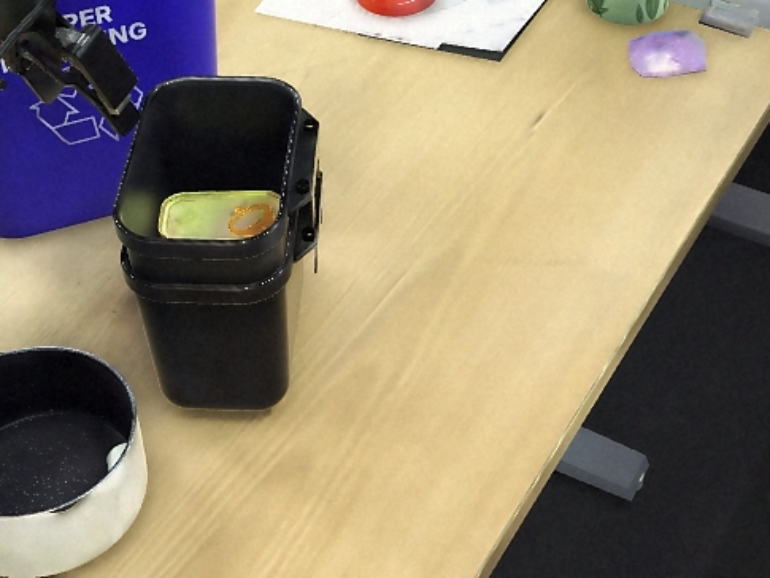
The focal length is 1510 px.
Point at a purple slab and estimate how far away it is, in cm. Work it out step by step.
Position in the image: (667, 59)
Endpoints: (630, 56), (704, 50)
Span in pixels = sqrt((704 - 630)^2 + (56 - 50)^2) = 74 px
True span ≈ 7.6 cm
Depth = focal length * true span / span in pixels = 1510 * 7.6 / 74 = 155.1 cm
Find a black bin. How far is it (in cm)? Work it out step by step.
Position in the image: (280, 143)
Endpoints: (121, 177), (315, 182)
Span in pixels = sqrt((315 - 121)^2 + (182 - 177)^2) = 194 px
True span ≈ 14.5 cm
Depth = focal length * true span / span in pixels = 1510 * 14.5 / 194 = 112.9 cm
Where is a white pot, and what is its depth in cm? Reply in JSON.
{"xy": [19, 489], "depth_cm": 116.9}
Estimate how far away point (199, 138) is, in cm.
124.2
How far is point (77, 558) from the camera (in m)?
1.104
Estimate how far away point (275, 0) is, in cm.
164.4
